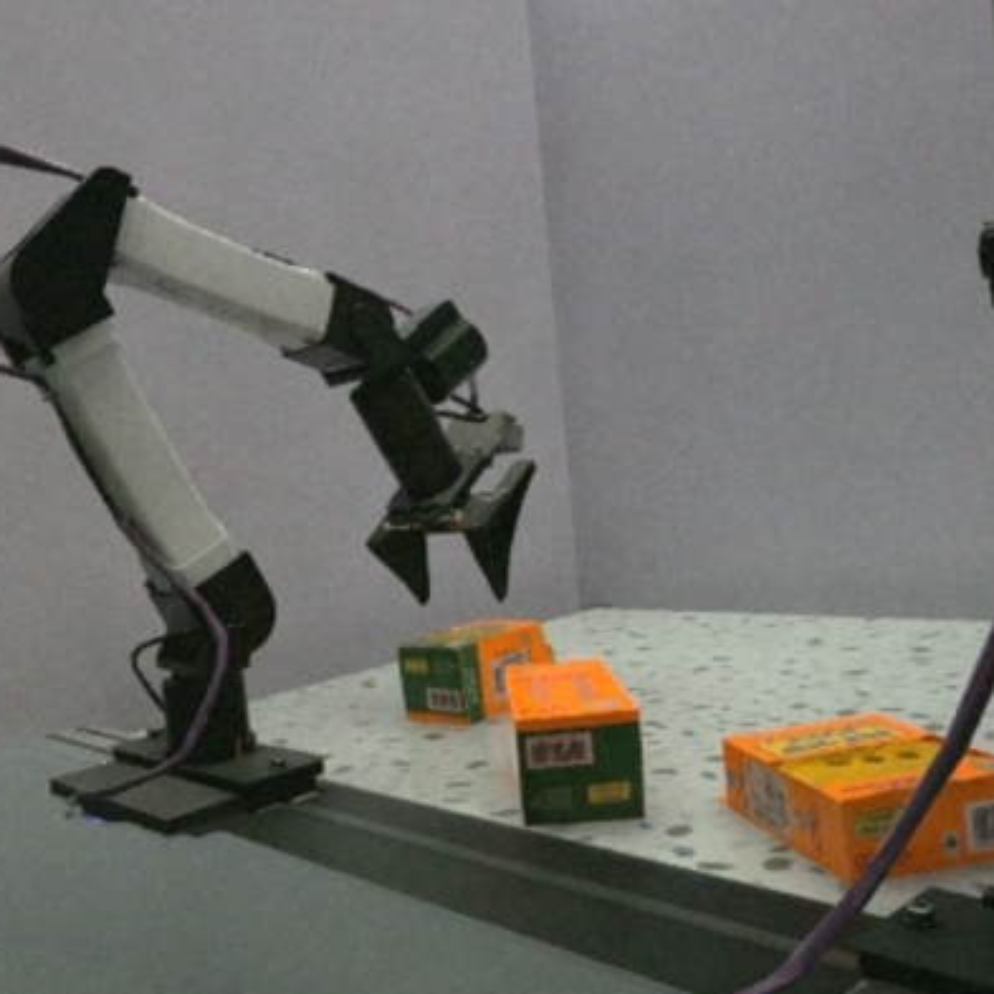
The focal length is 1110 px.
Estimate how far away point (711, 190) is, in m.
1.334
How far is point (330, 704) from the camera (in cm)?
107.2
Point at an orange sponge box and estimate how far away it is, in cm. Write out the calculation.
Location: (565, 722)
Edge pixels: (511, 748), (642, 736)
Span in pixels = √((642 - 511)² + (748 - 736)²) = 132 px
Real span ≈ 7.6 cm
Depth = focal length × real span / span in pixels = 1110 × 7.6 / 132 = 63.9 cm
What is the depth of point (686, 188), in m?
1.360
